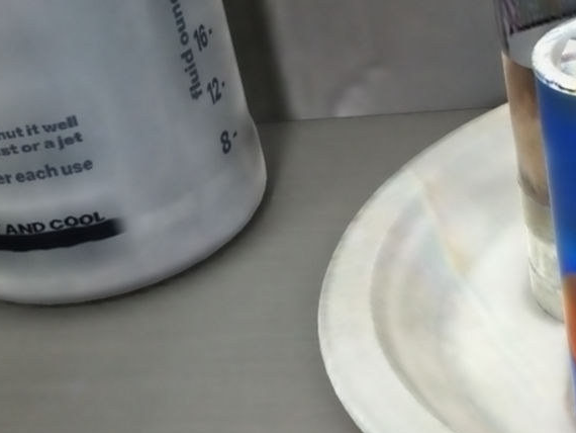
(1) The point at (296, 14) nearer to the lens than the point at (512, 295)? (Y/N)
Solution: N.
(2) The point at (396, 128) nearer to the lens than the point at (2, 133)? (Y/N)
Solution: N.
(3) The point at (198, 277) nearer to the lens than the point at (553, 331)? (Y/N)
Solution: N.
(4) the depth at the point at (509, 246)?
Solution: ~16.2 in.
